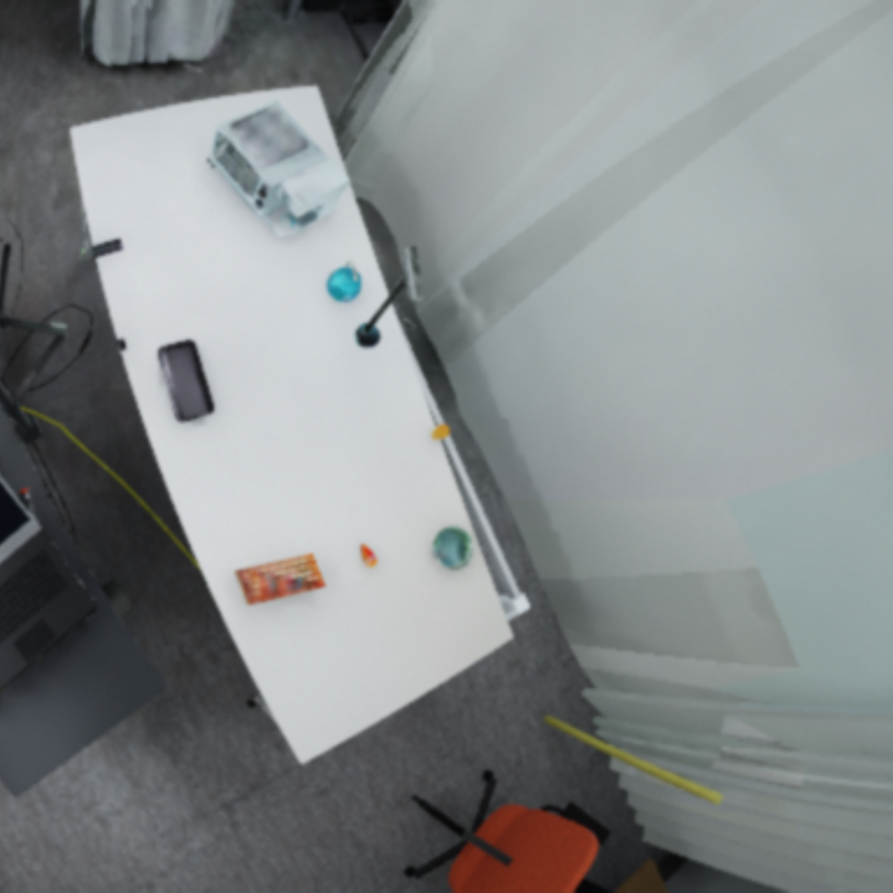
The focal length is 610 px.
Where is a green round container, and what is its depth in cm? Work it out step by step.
Location: (452, 543)
Endpoints: (452, 525), (452, 569)
Size in the image = 569 − 525 = 44 px
Physical size ≈ 14.0 cm
Depth = focal length × physical size ÷ size in the image = 610 × 14.0 ÷ 44 = 194.1 cm
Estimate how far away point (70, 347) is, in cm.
209.1
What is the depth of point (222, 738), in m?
2.065
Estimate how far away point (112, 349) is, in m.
2.184
